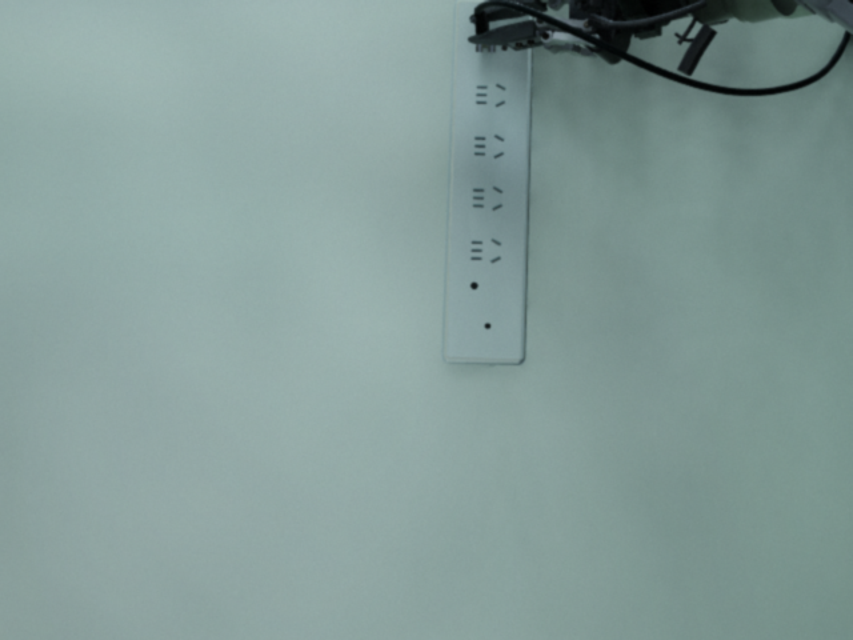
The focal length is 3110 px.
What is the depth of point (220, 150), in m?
2.311
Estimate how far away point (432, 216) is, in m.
2.289
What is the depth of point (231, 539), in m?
2.199
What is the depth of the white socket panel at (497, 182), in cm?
231.4
